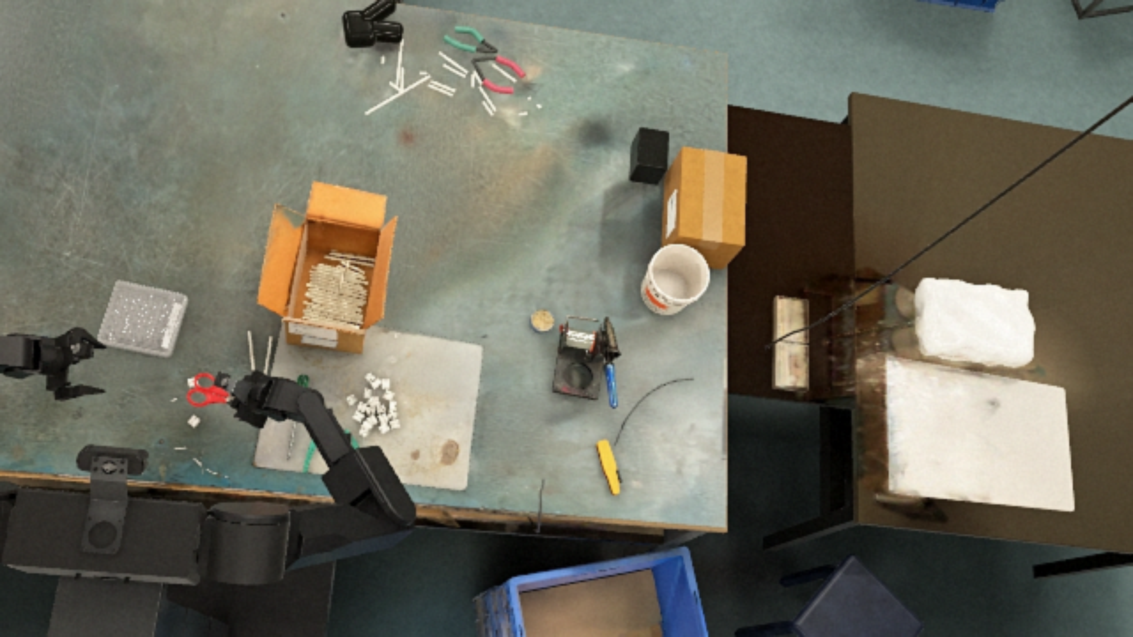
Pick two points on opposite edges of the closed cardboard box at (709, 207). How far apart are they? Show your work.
True span ≈ 19.8 cm
Edge pixels: (664, 206), (745, 208)
Span in pixels = √((745 − 664)² + (208 − 206)²) = 81 px
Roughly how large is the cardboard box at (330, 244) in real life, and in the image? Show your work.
True span ≈ 35.5 cm
Edge pixels: (313, 348), (340, 185)
Span in pixels = √((340 − 313)² + (348 − 185)²) = 165 px
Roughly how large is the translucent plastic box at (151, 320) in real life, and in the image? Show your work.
True span ≈ 15.5 cm
Edge pixels: (106, 311), (180, 327)
Span in pixels = √((180 − 106)² + (327 − 311)²) = 76 px
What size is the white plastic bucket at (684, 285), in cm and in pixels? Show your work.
True span ≈ 17.1 cm
Edge pixels: (659, 313), (692, 247)
Span in pixels = √((692 − 659)² + (313 − 247)²) = 74 px
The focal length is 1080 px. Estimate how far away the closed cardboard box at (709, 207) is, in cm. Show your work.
Depth = focal length × true span ÷ span in pixels = 1080 × 19.8 ÷ 81 = 264.0 cm
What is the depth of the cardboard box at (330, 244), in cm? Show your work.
Depth = focal length × true span ÷ span in pixels = 1080 × 35.5 ÷ 165 = 232.4 cm
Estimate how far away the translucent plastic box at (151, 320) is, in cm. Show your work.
Depth = focal length × true span ÷ span in pixels = 1080 × 15.5 ÷ 76 = 220.3 cm
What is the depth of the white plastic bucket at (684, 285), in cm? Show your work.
Depth = focal length × true span ÷ span in pixels = 1080 × 17.1 ÷ 74 = 249.6 cm
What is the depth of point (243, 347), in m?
2.338
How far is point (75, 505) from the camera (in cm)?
159.4
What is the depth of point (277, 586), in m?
2.701
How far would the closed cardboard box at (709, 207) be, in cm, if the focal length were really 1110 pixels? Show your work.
Depth = focal length × true span ÷ span in pixels = 1110 × 19.8 ÷ 81 = 271.3 cm
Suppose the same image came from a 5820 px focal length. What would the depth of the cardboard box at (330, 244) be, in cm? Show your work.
Depth = focal length × true span ÷ span in pixels = 5820 × 35.5 ÷ 165 = 1252.2 cm
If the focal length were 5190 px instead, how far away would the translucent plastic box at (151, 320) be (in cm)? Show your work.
Depth = focal length × true span ÷ span in pixels = 5190 × 15.5 ÷ 76 = 1058.5 cm
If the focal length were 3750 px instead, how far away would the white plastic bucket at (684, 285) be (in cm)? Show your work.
Depth = focal length × true span ÷ span in pixels = 3750 × 17.1 ÷ 74 = 866.6 cm
